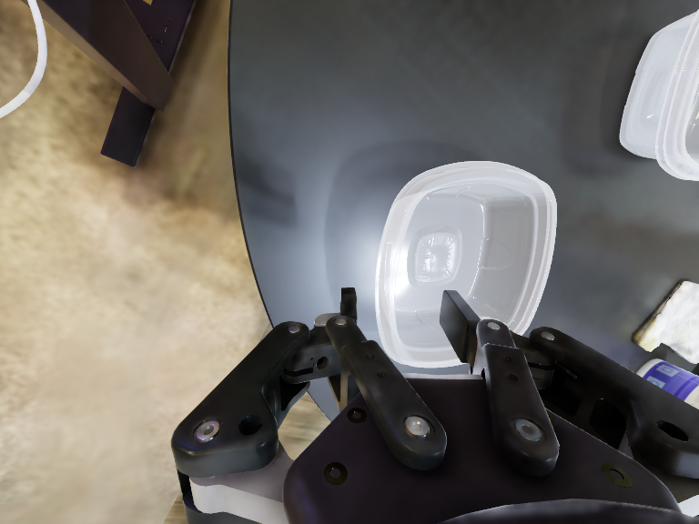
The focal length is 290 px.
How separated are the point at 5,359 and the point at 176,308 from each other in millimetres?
442

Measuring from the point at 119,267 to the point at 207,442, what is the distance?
101.4 cm

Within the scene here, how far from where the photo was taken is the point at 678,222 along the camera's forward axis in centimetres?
44.1

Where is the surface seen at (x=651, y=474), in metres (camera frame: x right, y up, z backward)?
(0.067, -0.047, -0.065)

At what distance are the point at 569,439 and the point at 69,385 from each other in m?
1.269

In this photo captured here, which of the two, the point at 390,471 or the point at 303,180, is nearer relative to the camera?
the point at 390,471

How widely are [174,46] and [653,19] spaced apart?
86.0 cm

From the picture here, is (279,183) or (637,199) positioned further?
(637,199)

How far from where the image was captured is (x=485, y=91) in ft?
0.871

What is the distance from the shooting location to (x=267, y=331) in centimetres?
107.6

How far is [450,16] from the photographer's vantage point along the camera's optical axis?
0.773 ft

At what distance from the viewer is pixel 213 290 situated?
965 millimetres

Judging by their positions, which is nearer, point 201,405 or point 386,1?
point 201,405

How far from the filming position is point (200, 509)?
6.9 cm

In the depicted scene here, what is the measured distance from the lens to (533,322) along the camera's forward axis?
38.4 cm

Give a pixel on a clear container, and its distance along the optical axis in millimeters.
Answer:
(647, 126), 310 millimeters

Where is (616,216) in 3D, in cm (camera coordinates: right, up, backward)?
(35.0, 6.0, -38.4)

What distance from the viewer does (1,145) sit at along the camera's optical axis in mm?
699
